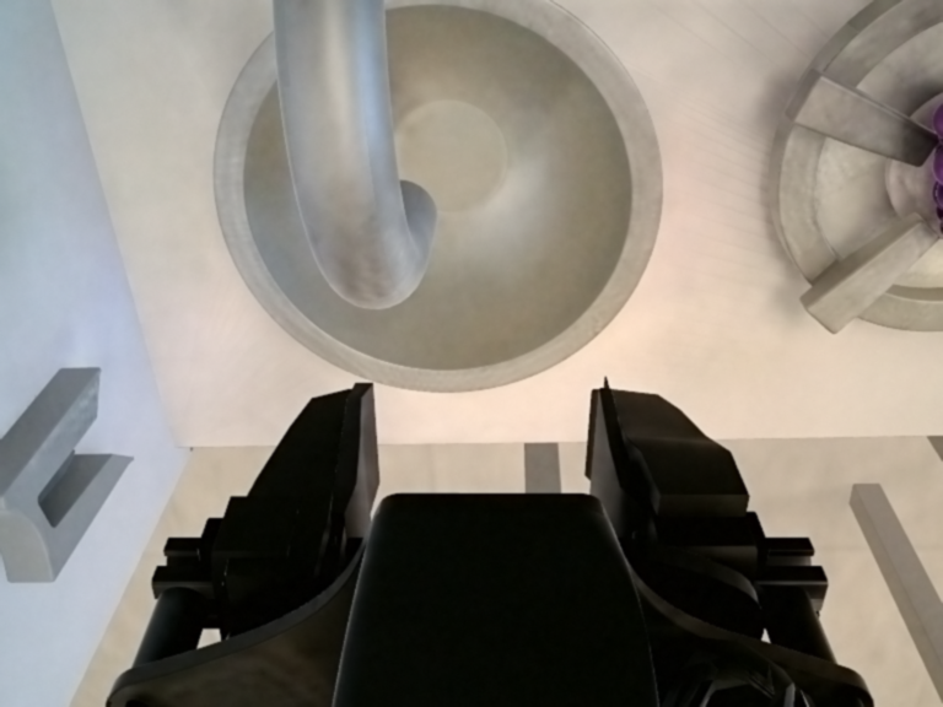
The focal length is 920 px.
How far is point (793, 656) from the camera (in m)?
0.118
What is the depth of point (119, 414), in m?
0.347
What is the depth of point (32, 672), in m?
0.282
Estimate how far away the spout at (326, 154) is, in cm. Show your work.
True size ≈ 1.9 cm
Edges: (289, 164), (393, 138)
Size in the image = √((393 − 289)² + (164 − 138)²) = 107 px
Depth = focal length × true size / size in the image = 920 × 1.9 / 107 = 16.3 cm
